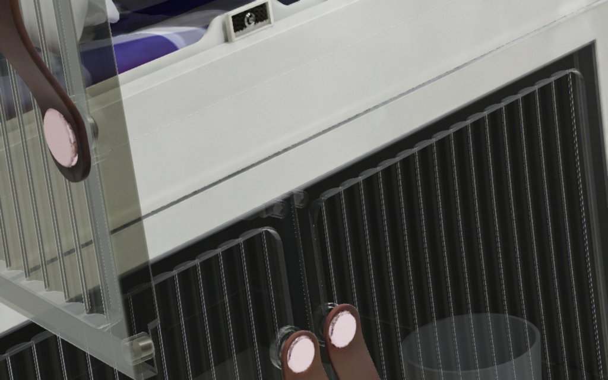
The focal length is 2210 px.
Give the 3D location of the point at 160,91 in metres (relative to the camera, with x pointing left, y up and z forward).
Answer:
(0.051, 0.035, 0.789)

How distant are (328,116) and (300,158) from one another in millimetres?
21

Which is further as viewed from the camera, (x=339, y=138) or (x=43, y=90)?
(x=339, y=138)

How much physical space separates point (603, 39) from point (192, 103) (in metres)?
0.250

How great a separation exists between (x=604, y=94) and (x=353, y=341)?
18.6cm

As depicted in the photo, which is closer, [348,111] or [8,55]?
[8,55]

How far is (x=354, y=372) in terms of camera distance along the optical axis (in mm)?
876

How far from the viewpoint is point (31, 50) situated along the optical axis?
1.687ft

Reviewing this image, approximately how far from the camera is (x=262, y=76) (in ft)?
2.705

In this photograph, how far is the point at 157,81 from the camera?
79.0cm

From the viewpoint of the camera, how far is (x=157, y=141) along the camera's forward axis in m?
0.791

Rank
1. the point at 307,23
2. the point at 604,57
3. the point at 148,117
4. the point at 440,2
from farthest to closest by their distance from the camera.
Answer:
the point at 604,57
the point at 440,2
the point at 307,23
the point at 148,117

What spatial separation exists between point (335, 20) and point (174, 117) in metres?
0.089

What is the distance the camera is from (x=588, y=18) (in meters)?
0.967

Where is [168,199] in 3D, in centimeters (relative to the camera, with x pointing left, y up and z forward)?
(4.9, -0.4, 79.9)

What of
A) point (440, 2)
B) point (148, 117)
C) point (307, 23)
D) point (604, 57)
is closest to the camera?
point (148, 117)

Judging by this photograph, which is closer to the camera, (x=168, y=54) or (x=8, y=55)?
(x=8, y=55)

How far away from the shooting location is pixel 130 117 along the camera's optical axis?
0.780m

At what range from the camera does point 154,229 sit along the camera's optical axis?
79.6 centimetres

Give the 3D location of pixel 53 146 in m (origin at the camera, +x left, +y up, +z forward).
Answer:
(0.061, 0.010, 0.538)

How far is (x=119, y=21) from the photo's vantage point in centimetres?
93.3

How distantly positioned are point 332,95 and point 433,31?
6.3 centimetres
